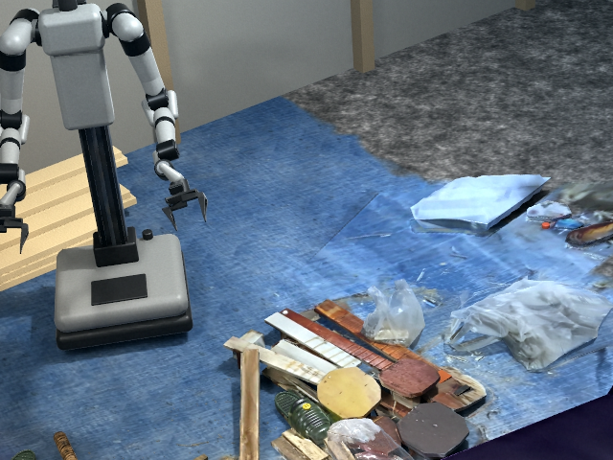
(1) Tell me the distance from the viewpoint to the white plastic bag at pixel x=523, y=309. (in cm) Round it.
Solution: roughly 399 cm
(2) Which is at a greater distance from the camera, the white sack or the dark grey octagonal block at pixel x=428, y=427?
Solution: the white sack
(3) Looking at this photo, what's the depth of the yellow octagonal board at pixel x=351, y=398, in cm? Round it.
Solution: roughly 370 cm
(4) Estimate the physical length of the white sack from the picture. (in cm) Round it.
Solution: roughly 48 cm
